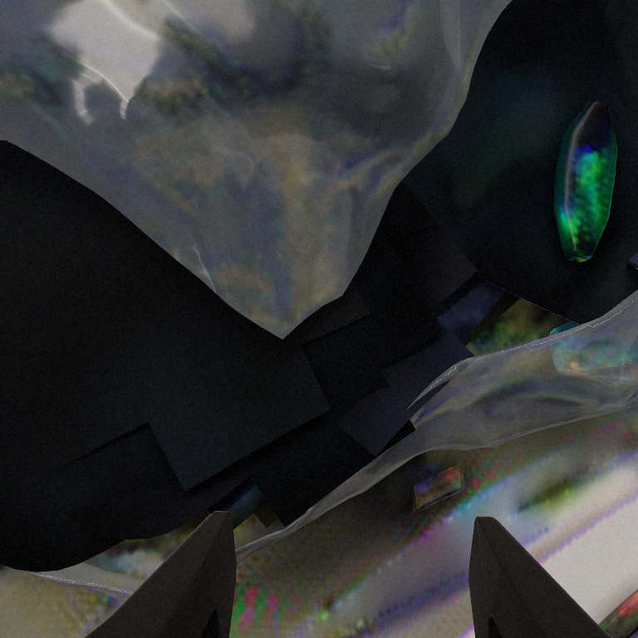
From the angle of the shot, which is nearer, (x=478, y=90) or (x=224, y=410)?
(x=224, y=410)

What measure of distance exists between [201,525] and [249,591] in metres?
0.115

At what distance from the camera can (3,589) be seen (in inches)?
7.45

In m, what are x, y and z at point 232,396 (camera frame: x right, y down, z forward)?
(-0.024, 0.022, 0.181)

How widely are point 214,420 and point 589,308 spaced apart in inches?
5.09

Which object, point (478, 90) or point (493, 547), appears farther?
point (478, 90)

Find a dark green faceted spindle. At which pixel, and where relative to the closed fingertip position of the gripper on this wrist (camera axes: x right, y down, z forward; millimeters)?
(583,159), offset (86, -93, 116)

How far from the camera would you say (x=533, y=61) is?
24.6 cm

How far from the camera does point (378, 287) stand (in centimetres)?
19.7

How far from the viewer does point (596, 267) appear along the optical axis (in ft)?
0.728

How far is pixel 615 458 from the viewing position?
0.235 meters

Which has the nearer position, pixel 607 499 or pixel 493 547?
pixel 493 547

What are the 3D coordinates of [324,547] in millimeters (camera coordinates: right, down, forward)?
(2, 74, 208)

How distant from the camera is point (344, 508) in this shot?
0.213m

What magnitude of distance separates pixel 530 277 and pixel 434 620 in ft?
0.380

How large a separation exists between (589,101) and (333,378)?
151mm

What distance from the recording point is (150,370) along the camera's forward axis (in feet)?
0.592

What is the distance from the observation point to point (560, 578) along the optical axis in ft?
0.716

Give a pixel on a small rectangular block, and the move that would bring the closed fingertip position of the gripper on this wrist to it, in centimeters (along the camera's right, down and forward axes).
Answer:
(434, 485), offset (3.3, 1.8, 10.7)
